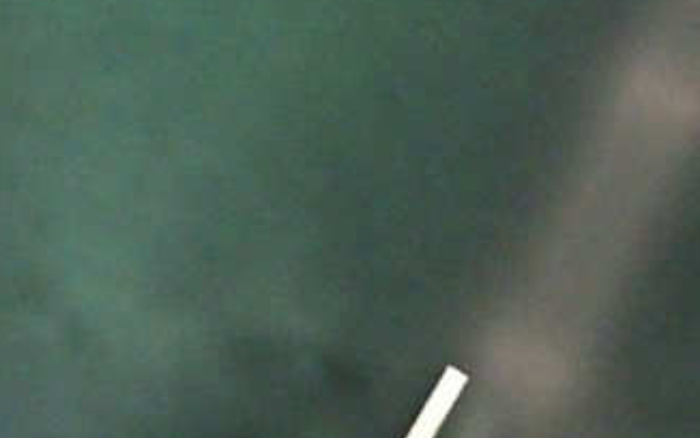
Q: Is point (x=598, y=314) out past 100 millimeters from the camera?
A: yes
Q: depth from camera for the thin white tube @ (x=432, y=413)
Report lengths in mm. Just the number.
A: 189
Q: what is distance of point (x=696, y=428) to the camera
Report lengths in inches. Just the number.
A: 7.6
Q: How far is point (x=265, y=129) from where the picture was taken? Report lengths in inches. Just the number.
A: 7.9
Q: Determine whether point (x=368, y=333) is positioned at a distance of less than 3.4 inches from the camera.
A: no
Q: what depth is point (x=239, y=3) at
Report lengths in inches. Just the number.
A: 8.0
